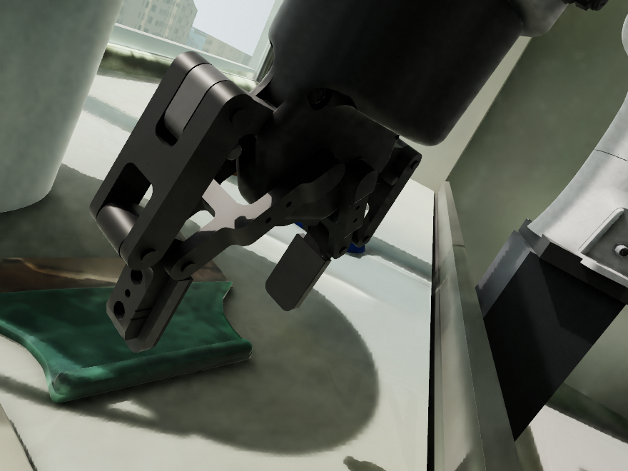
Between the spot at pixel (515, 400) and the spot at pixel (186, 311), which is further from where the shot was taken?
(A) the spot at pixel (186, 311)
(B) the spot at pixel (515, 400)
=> B
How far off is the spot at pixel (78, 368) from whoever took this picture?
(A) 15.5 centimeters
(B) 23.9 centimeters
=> B
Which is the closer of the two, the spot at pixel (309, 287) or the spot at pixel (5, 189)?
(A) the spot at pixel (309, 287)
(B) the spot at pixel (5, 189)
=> A
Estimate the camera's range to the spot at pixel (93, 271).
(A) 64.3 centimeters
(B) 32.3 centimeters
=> B
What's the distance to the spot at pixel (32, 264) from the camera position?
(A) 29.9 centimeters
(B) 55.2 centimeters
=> A
